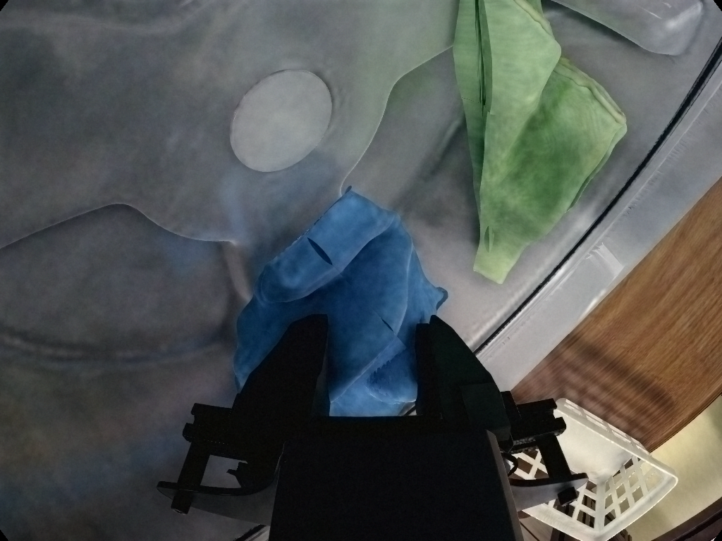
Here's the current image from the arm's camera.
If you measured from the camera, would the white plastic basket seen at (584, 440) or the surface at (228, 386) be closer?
the surface at (228, 386)

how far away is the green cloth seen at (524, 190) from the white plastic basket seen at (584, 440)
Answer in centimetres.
25.4 centimetres

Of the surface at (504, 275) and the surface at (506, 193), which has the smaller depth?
the surface at (506, 193)

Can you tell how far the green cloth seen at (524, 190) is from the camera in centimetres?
9.6 centimetres

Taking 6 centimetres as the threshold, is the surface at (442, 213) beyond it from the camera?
yes

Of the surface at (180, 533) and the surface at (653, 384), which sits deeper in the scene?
the surface at (653, 384)

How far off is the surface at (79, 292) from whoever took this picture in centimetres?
6.6 centimetres

